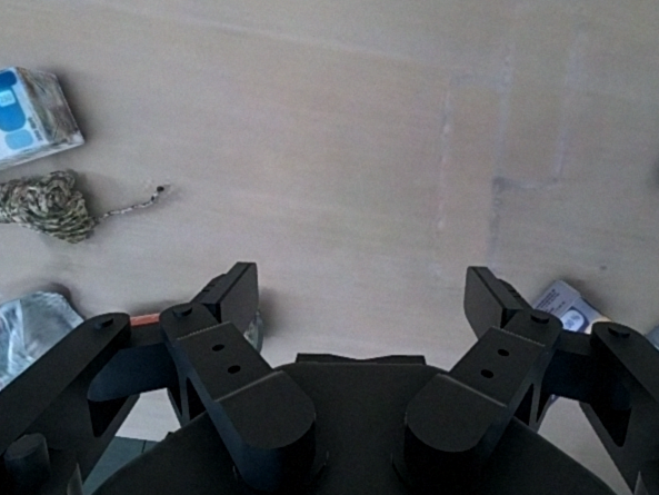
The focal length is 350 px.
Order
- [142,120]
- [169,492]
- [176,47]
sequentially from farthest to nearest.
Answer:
[142,120] → [176,47] → [169,492]

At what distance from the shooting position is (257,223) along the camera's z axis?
351 mm

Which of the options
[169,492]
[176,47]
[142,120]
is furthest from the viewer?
[142,120]

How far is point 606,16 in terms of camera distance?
26.2 centimetres

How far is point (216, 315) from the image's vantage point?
0.381ft

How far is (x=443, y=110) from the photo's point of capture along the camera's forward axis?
301 millimetres

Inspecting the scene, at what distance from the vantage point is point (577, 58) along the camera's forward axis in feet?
0.90

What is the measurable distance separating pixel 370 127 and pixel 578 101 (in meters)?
0.19

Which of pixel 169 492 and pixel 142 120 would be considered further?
pixel 142 120

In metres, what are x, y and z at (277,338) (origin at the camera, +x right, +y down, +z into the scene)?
(-0.048, 0.088, 0.388)

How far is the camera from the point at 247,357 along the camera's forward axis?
0.08 m

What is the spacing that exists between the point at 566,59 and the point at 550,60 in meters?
0.01

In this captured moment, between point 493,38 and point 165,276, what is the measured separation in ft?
1.25

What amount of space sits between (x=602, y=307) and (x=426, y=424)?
395 mm

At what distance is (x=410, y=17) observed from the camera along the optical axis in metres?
0.28

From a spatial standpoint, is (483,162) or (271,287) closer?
(483,162)

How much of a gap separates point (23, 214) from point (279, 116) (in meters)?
0.23

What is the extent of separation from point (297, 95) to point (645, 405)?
30.8 centimetres

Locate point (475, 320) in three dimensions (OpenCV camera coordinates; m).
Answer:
(0.056, 0.026, 0.132)

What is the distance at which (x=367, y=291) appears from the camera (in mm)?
363

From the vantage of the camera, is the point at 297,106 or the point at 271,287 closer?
the point at 297,106

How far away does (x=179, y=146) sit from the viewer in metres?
0.34

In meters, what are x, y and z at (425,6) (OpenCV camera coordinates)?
(0.085, -0.211, 0.275)
